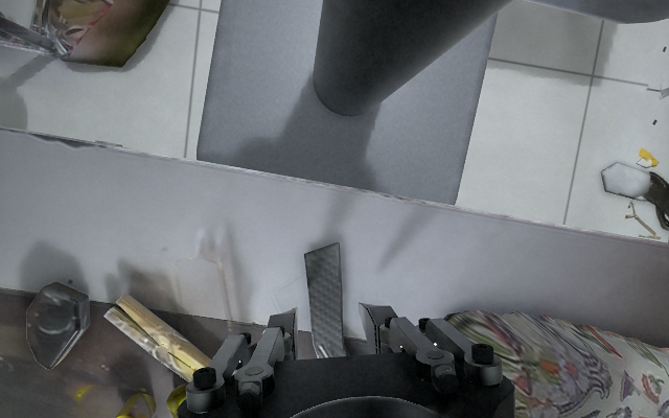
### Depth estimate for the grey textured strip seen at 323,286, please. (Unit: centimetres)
24

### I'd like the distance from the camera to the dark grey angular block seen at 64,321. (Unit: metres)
0.22

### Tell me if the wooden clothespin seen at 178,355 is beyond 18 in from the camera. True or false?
false

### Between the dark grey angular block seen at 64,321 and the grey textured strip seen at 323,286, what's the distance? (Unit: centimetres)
14

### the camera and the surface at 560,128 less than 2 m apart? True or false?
true

